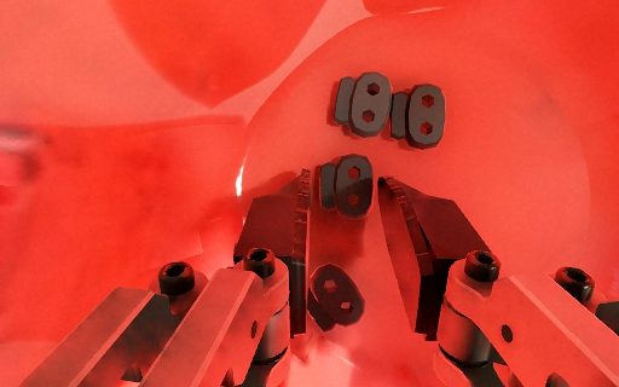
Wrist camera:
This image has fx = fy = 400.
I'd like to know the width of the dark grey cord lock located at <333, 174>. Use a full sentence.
In reality, the dark grey cord lock located at <333, 174> is 0.7 inches wide.

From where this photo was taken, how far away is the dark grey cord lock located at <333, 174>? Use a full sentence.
The camera is separated from the dark grey cord lock located at <333, 174> by 5.2 inches.

